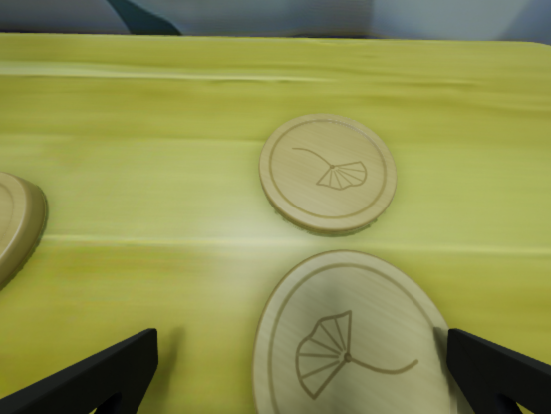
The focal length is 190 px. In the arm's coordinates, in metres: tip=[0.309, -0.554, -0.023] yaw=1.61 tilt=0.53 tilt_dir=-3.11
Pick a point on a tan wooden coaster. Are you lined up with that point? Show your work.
Tan wooden coaster: at (355, 187)
Going straight down, the gripper lands at: (300, 340)
Gap right in the image ≈ 0.032 m
Gap up in the image ≈ 0.065 m
Image right, in the arm's axes = (cos(yaw), sin(yaw)) = (cos(1.61), sin(1.61)) = (-0.039, 0.999)
Image up, in the arm's axes = (-sin(yaw), cos(yaw)) = (-0.999, -0.039)
Move = gap right · image right + gap up · image up = 0.032 · (-0.039, 0.999) + 0.065 · (-0.999, -0.039) = (-0.066, 0.029) m
Target = tip + move = (0.309, -0.554) + (-0.066, 0.029) = (0.243, -0.525) m
Distance to move = √((-0.066)² + 0.029²) = 0.072 m
Lined up (within 0.02 m)? 0.072 ≥ 0.02, so no
